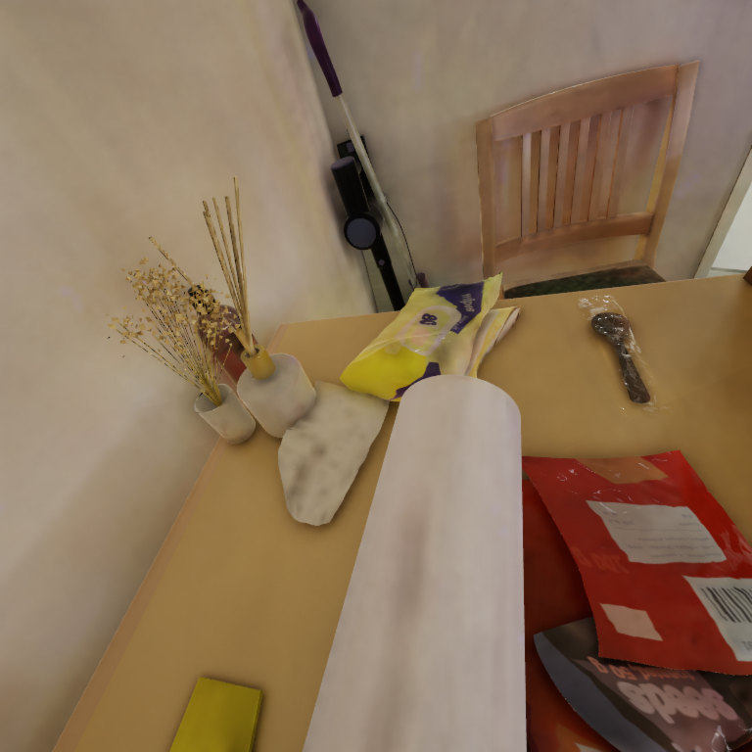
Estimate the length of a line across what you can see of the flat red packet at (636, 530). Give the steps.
Physical size ≈ 14.4 cm
Opposite edges: (634, 456), (642, 663)
Apparent size = √((642 - 634)² + (663 - 456)²) = 207 px
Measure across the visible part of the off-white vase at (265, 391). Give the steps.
Physical size ≈ 7.5 cm
Opposite edges: (246, 407), (300, 364)
Apparent size = √((300 - 246)² + (407 - 364)²) = 69 px
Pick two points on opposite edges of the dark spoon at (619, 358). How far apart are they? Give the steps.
Physical size ≈ 4.6 cm
Opposite edges: (603, 367), (640, 349)
Apparent size = √((640 - 603)² + (367 - 349)²) = 41 px
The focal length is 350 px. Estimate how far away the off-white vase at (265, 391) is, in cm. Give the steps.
Depth = focal length × physical size / apparent size = 350 × 7.5 / 69 = 38.0 cm
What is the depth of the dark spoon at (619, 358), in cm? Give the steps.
Depth = focal length × physical size / apparent size = 350 × 4.6 / 41 = 39.3 cm
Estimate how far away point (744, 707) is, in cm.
17.3
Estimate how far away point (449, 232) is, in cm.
114.7
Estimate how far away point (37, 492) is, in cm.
27.6
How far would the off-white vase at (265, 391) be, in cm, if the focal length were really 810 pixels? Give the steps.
Depth = focal length × physical size / apparent size = 810 × 7.5 / 69 = 88.0 cm
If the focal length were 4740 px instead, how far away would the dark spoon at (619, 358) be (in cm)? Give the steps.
Depth = focal length × physical size / apparent size = 4740 × 4.6 / 41 = 531.8 cm
